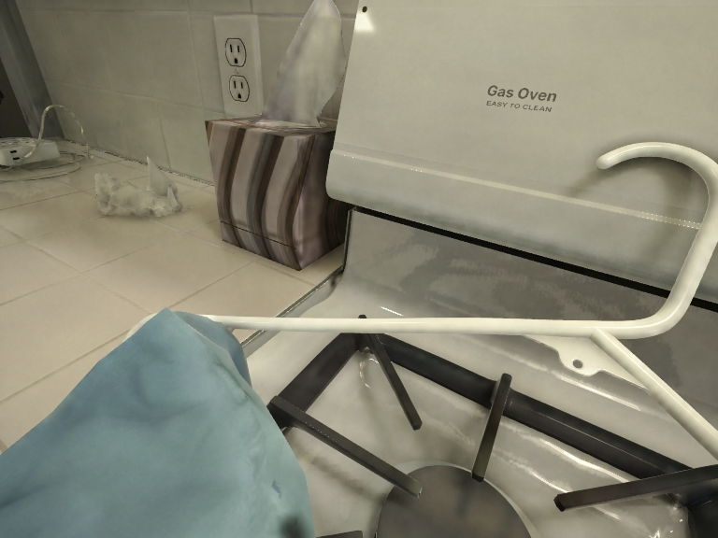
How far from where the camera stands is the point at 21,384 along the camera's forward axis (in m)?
0.220

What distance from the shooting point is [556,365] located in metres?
0.276

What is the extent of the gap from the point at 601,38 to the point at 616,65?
1.6 centimetres

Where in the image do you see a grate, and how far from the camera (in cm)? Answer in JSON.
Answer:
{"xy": [692, 488], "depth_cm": 18.6}

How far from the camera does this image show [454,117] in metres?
0.220

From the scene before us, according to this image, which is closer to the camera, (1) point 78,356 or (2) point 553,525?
(2) point 553,525

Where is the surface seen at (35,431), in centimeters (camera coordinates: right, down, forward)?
(-10.0, 5.0, 10.7)

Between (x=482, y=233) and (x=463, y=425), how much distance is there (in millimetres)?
136

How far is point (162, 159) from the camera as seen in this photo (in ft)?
1.969

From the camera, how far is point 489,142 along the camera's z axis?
8.38 inches

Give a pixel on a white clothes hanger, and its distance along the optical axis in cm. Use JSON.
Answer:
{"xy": [567, 337], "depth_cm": 14.5}

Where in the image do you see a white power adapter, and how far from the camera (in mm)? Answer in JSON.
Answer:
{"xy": [32, 153], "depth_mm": 535}

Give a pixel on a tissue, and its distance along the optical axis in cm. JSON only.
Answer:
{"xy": [321, 44], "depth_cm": 30.3}

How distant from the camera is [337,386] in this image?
0.864ft

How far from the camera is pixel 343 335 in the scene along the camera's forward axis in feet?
0.956

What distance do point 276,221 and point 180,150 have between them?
1.116 feet

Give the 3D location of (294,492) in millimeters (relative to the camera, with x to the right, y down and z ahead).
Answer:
(-18, 64, 100)

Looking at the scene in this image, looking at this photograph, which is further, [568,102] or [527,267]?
[527,267]

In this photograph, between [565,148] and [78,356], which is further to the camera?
[78,356]

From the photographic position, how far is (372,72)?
240 mm

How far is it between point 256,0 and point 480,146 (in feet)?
1.113
